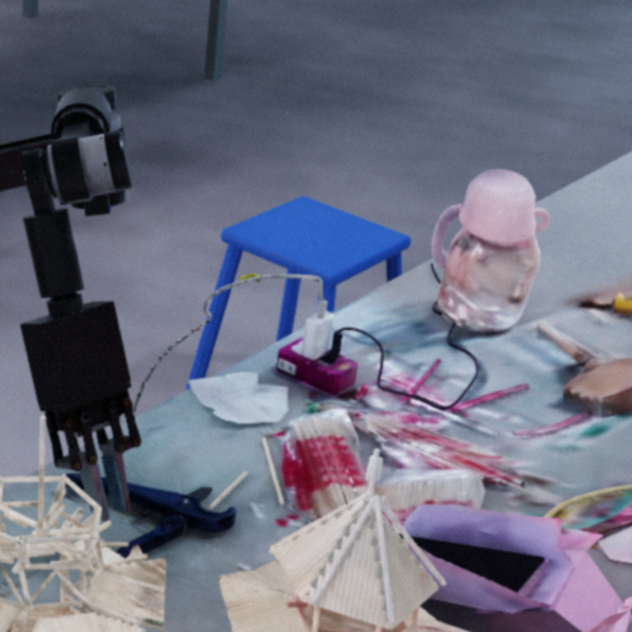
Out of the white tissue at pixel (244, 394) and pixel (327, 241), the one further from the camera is pixel (327, 241).
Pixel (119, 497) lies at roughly 1.46m from the camera.
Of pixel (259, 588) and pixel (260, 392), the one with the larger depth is pixel (260, 392).
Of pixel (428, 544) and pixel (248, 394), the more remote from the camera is pixel (248, 394).
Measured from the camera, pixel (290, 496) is 1.59m away.
